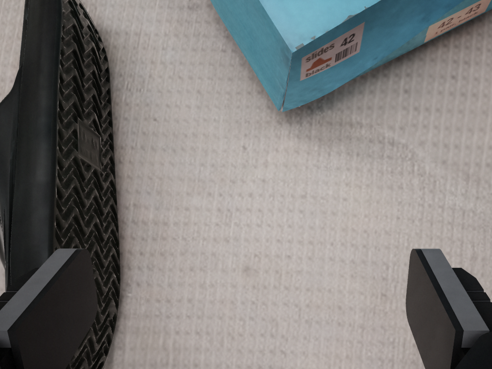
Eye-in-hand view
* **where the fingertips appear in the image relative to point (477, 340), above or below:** above
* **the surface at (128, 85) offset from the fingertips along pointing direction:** 258 millimetres
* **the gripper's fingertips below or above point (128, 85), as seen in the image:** below
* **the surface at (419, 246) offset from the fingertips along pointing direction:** 195 millimetres
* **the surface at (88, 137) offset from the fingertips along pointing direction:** 192 millimetres
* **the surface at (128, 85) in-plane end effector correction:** left 112 millimetres, then up 9 millimetres
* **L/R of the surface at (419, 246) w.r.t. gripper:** right
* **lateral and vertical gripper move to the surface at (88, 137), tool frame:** left 121 millimetres, then down 14 millimetres
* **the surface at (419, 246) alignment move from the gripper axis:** right 104 millimetres, then down 96 millimetres
